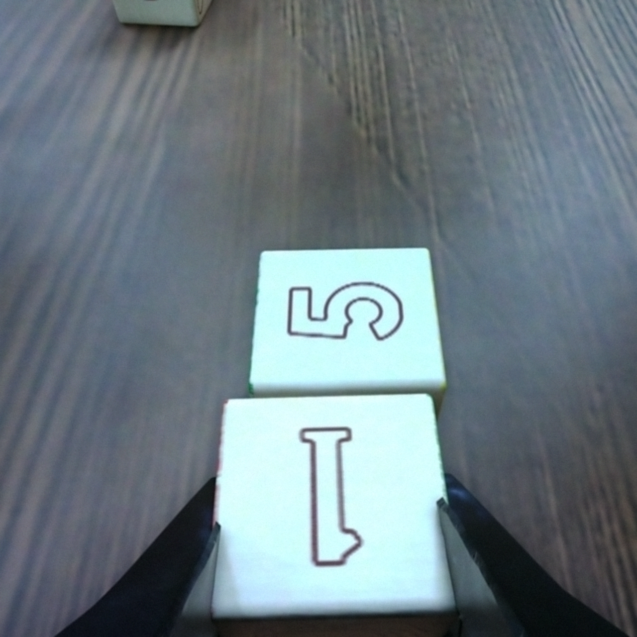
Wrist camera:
pixel (265,187) vs pixel (391,577) farther - pixel (265,187)
pixel (34,170) distance from lens - 175 millimetres
camera range to pixel (492,234) - 153 millimetres
